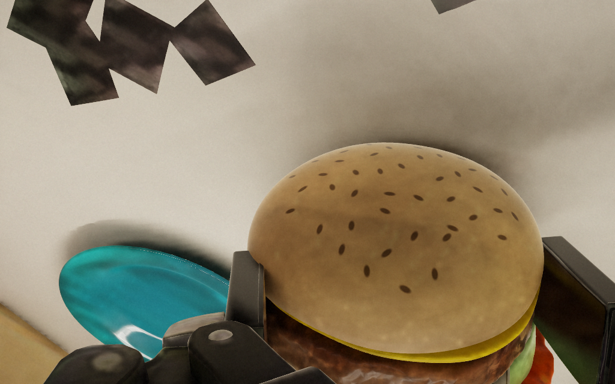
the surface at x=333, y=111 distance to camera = 7.1 inches.
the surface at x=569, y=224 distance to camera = 7.5 inches.
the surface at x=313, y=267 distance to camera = 5.5 inches.
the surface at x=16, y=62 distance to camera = 7.9 inches.
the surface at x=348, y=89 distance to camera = 6.9 inches.
